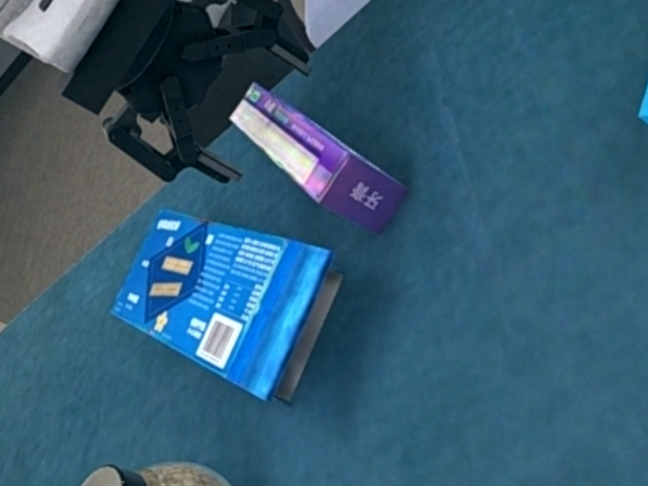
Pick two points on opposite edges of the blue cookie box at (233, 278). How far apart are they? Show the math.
Physical size ≈ 9.7 cm
Edge pixels: (197, 362), (254, 231)
Size in the image = √((254 − 197)² + (362 − 231)²) = 143 px
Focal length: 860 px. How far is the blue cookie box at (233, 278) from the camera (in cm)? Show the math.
Depth = focal length × physical size ÷ size in the image = 860 × 9.7 ÷ 143 = 58.3 cm
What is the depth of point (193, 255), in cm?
65.5
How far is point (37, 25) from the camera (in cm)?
48.8
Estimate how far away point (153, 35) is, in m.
0.541
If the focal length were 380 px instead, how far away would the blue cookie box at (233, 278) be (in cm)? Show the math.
Depth = focal length × physical size ÷ size in the image = 380 × 9.7 ÷ 143 = 25.8 cm
